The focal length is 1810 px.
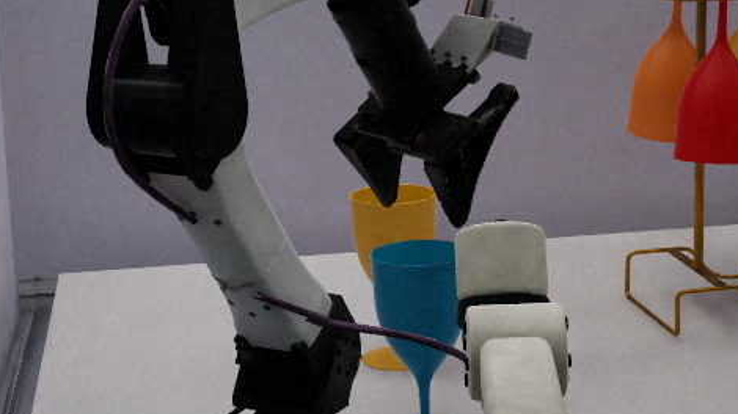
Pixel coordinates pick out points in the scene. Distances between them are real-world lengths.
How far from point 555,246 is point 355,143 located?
0.665 metres

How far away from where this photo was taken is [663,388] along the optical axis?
64.94 inches

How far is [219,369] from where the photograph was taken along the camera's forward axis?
175.6cm

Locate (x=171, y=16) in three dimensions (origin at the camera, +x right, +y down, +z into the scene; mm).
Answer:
(-133, -128, 1214)

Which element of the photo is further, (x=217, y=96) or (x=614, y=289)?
(x=614, y=289)

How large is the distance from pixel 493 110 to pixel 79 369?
55.3 centimetres

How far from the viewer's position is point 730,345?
1.758 metres

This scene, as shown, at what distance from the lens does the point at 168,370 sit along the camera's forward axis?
5.768 feet

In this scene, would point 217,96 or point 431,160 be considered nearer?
point 217,96

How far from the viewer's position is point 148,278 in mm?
2085

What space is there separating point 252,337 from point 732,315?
669 mm

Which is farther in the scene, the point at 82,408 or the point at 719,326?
the point at 719,326

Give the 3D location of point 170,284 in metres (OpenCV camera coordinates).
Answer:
(-0.226, 0.088, 2.055)

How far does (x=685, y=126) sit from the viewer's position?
1730 millimetres

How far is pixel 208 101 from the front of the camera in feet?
3.906

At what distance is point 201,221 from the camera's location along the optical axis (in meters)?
1.265

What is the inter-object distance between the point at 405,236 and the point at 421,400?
0.206 m
